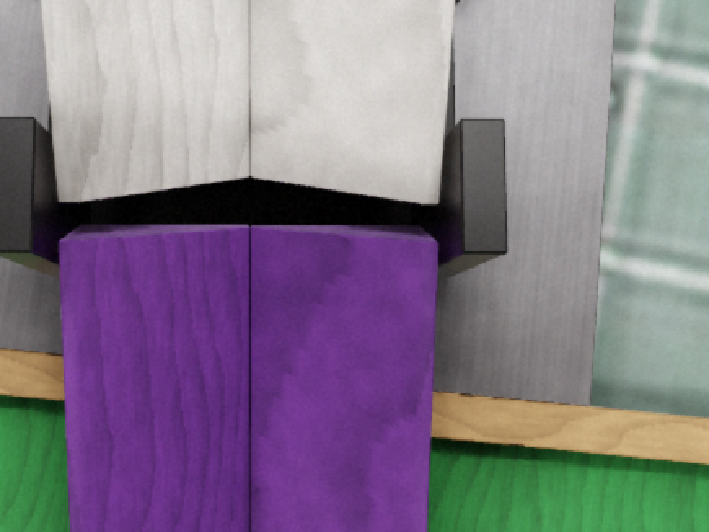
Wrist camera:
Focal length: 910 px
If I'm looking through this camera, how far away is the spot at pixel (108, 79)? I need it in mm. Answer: 123 mm.
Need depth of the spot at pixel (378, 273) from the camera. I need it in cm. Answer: The depth is 13.4 cm.
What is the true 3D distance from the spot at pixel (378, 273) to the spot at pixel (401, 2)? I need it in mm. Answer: Roughly 38 mm in a straight line.
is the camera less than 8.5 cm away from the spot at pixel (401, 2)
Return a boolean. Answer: false
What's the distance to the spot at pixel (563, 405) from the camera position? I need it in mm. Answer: I'd estimate 166 mm.
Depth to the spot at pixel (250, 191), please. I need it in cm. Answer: 15.9 cm from the camera.
